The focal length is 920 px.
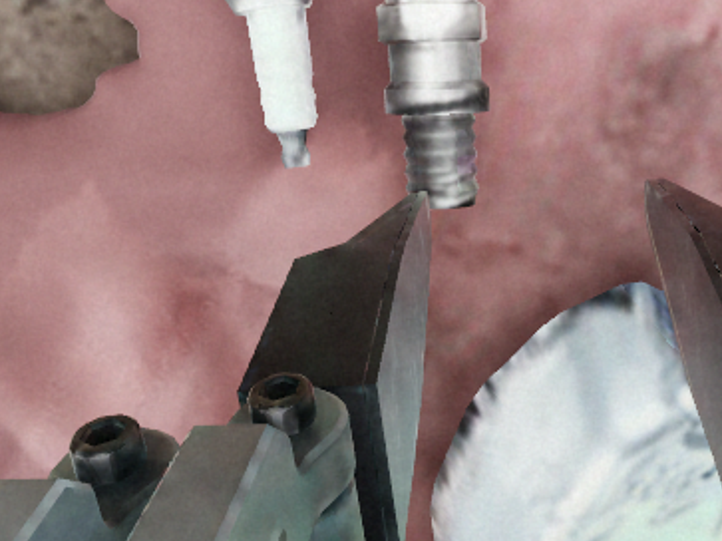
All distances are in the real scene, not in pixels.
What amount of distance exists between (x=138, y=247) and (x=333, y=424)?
0.448 feet

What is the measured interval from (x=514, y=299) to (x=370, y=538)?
0.11 m

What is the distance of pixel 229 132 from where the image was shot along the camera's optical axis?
201mm

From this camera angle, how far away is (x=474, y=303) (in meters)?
0.20

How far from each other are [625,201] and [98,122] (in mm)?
116

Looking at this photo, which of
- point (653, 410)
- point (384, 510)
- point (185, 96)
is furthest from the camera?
point (185, 96)

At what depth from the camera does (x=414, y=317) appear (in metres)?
0.11

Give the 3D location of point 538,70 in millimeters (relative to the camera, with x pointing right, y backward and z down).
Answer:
(37, -188, -42)

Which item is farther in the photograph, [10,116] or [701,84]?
[10,116]

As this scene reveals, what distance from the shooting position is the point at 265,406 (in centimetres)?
7.4

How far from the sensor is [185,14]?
19.6cm

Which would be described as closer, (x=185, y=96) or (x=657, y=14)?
(x=657, y=14)

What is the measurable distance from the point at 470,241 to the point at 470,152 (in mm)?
25

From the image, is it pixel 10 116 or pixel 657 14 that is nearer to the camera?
pixel 657 14

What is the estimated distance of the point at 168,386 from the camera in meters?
0.21

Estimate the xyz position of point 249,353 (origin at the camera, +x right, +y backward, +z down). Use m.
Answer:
(-0.024, -0.208, 0.018)

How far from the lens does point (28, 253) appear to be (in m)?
0.20

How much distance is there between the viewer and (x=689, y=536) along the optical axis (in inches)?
7.39

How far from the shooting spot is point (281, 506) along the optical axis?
2.61 inches

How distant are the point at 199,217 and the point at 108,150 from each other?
25mm

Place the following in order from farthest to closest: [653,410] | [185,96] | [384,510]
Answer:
[185,96] → [653,410] → [384,510]

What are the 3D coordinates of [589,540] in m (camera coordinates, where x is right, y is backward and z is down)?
(0.046, -0.187, 0.054)

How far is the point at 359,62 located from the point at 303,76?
0.90 inches
